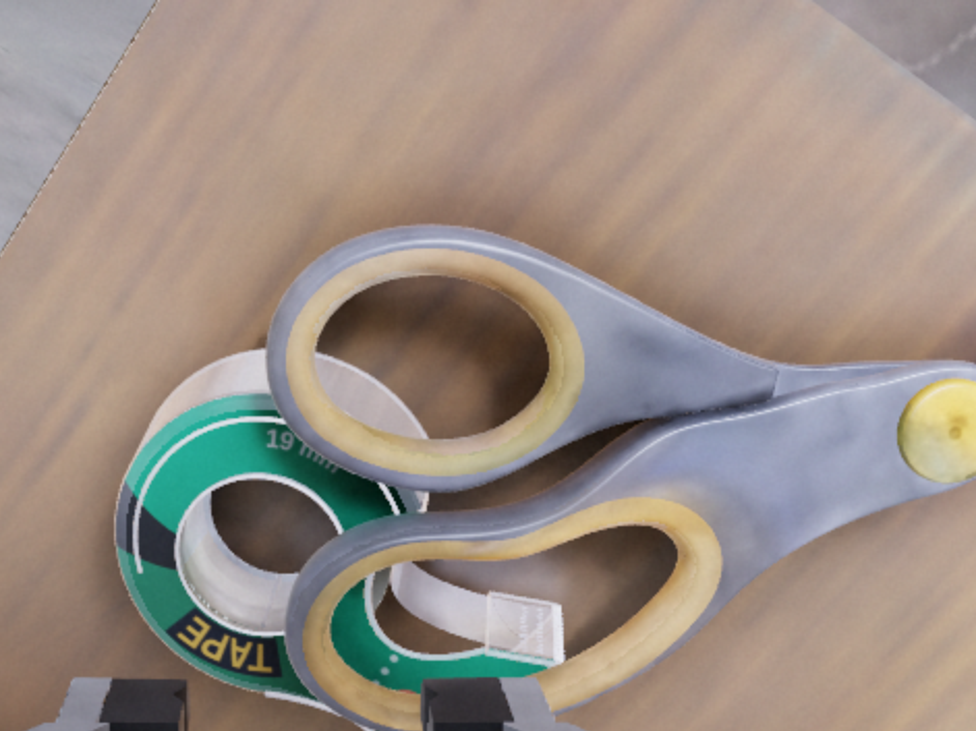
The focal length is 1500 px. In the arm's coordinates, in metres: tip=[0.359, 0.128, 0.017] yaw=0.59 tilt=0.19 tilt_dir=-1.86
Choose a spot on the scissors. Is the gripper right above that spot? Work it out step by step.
Scissors: pixel (819, 440)
Where the gripper would land: (344, 582)
Offset right in the image: about 0.072 m
Offset up in the image: about 0.024 m
Image right, in the arm's axes = (cos(yaw), sin(yaw)) = (cos(0.59), sin(0.59)) = (0.831, 0.556)
Image up, in the arm's axes = (-sin(yaw), cos(yaw)) = (-0.556, 0.831)
Move = offset right * image right + offset up * image up = 0.072 * (0.831, 0.556) + 0.024 * (-0.556, 0.831) = (0.046, 0.060) m
New position = tip + move = (0.359, 0.128) + (0.046, 0.060) = (0.405, 0.188) m
Distance to move = sqrt(0.046^2 + 0.060^2) = 0.076 m
Lined up (within 0.02 m)? 0.076 >= 0.02, so no
